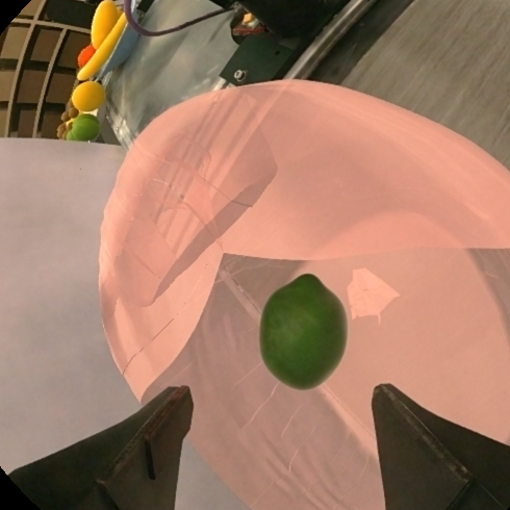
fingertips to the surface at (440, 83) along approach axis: 25 mm
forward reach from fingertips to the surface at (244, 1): 21 mm
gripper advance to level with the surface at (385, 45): 36 mm
